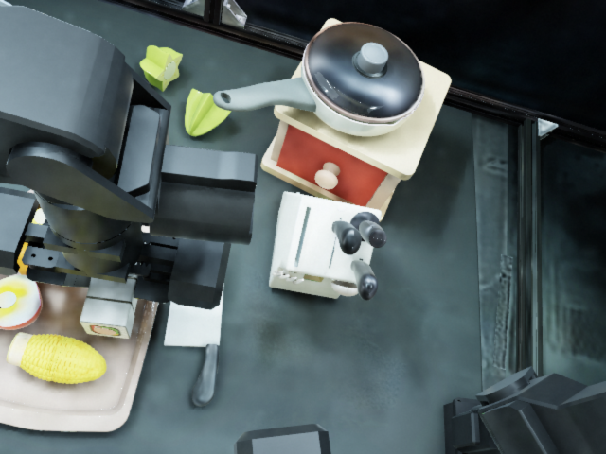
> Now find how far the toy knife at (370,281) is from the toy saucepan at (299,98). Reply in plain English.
About 19cm apart.
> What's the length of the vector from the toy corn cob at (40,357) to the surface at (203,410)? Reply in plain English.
15cm
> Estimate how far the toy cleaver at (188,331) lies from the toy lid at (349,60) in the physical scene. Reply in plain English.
I'd say 30cm.
